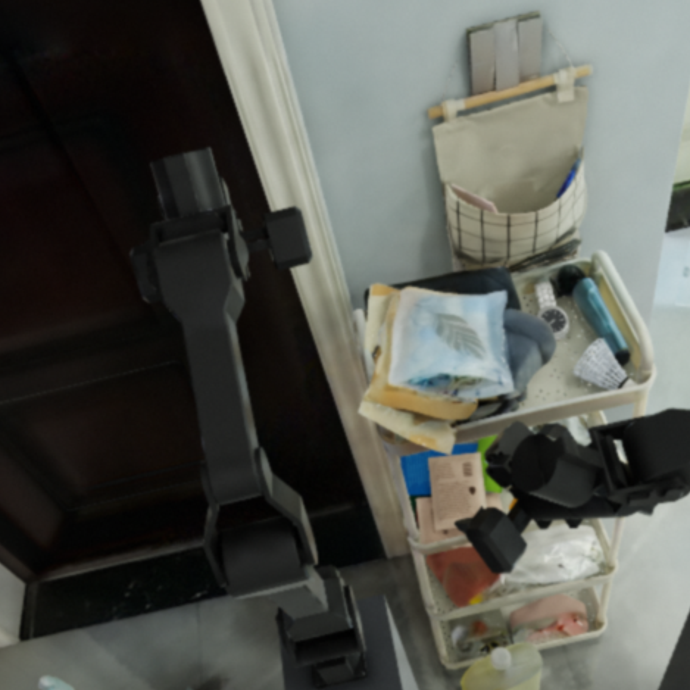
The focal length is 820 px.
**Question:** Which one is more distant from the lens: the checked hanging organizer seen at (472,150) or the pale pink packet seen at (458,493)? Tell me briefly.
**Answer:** Farther: the pale pink packet

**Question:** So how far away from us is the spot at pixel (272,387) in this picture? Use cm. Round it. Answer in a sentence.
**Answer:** The spot at pixel (272,387) sits about 162 cm away.

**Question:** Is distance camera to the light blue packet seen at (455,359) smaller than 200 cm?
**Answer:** Yes.

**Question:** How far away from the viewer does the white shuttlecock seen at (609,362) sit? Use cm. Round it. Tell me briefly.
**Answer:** 108 cm, roughly.

